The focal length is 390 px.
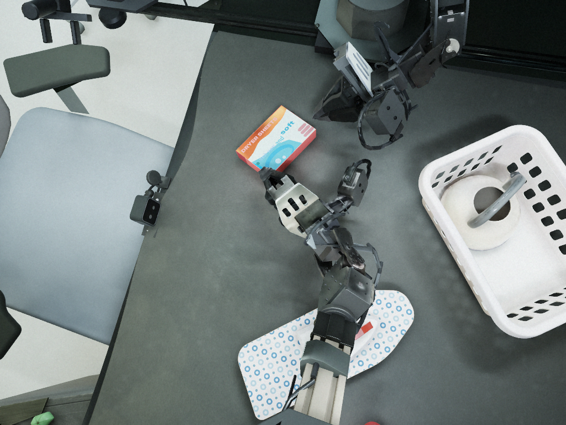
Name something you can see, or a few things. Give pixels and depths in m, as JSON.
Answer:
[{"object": "white basket", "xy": [515, 285], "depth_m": 0.632}]

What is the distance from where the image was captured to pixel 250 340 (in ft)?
2.12

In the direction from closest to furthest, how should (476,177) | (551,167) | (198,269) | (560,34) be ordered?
(551,167)
(476,177)
(198,269)
(560,34)

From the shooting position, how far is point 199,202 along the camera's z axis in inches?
28.19

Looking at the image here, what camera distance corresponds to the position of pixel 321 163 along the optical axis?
717 millimetres

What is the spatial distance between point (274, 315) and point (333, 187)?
0.804 ft

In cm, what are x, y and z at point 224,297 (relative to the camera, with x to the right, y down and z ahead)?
(-10.0, 14.5, 66.9)

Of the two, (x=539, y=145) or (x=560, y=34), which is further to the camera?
(x=560, y=34)

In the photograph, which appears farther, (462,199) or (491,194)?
(491,194)

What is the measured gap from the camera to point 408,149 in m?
0.71

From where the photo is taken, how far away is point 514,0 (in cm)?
77.3

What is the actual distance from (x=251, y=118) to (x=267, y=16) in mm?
216

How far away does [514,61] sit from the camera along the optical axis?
2.378 ft

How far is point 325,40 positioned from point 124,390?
2.353ft

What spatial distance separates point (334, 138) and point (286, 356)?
0.39 meters

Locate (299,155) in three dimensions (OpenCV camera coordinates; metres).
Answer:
(0.030, -0.106, 0.724)

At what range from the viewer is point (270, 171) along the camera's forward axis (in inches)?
24.86

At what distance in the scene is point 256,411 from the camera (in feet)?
1.92
